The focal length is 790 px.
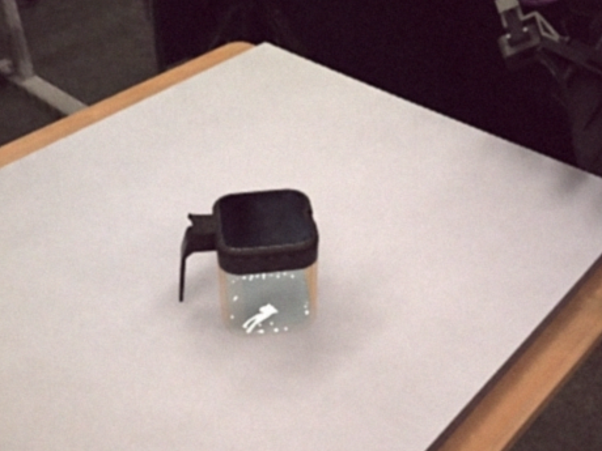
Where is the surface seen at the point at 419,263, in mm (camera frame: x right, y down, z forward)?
(102, 33, 681)

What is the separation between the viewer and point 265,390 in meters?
0.572

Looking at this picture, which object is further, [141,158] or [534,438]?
[534,438]

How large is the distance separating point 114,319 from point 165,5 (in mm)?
1824

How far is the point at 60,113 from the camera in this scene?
214.0cm

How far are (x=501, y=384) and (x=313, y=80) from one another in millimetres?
466

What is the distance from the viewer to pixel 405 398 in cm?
56.6

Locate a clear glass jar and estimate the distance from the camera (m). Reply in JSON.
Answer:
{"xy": [271, 289], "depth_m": 0.579}

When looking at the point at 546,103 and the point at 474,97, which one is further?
the point at 474,97

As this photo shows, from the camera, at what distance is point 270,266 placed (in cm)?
56.5

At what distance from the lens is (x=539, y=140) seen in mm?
1862

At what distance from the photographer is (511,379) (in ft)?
1.988

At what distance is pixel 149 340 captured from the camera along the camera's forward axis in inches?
23.99

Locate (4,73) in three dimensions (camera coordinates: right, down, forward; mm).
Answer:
(-865, -443, 2296)

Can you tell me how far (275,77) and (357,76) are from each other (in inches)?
51.42

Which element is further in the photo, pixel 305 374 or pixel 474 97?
pixel 474 97

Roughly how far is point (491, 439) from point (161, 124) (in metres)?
0.487

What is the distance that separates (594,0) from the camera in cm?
79.3
